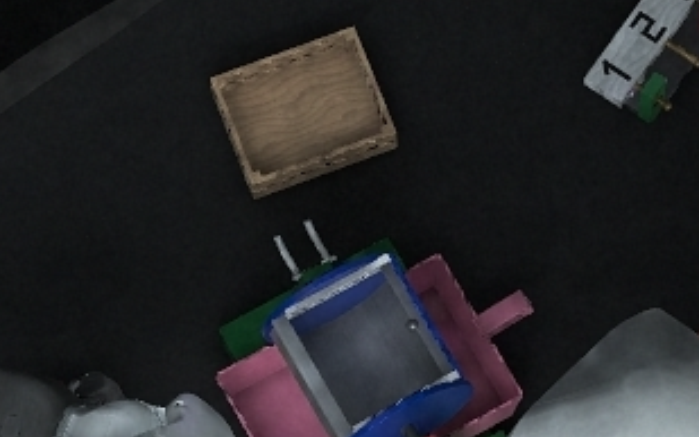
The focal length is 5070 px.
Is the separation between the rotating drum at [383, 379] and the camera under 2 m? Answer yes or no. no
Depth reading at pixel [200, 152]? 3.71 m
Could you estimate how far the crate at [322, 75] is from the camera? 3.72 m
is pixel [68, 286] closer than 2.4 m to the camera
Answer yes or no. no
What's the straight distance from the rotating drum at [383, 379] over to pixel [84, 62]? 0.35 m
